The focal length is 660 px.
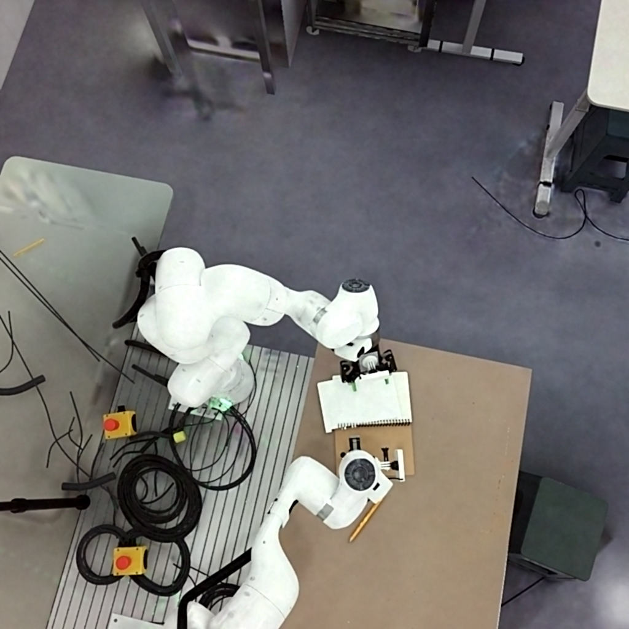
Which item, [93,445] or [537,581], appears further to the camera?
[537,581]

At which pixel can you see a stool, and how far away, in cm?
(571, 537), 212.1 cm

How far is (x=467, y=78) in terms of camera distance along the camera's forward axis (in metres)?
3.085

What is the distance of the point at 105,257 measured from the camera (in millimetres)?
2134

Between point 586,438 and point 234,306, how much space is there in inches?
74.09

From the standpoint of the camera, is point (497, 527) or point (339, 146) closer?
point (497, 527)

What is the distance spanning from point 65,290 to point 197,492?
777mm

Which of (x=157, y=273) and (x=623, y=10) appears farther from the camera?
(x=623, y=10)

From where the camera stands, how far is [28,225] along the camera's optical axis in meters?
2.175

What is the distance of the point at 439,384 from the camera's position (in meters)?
1.830

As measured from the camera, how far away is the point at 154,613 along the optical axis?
72.48 inches

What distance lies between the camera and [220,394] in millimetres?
1852

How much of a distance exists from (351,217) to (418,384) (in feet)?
4.176

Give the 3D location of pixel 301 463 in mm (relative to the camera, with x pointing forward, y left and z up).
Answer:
(1461, 28, -331)

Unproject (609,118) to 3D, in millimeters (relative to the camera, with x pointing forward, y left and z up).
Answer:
(2501, -1119, 746)

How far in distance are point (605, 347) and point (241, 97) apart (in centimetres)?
198.1

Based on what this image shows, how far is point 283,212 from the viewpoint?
2.954 metres

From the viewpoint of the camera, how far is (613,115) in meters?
2.503
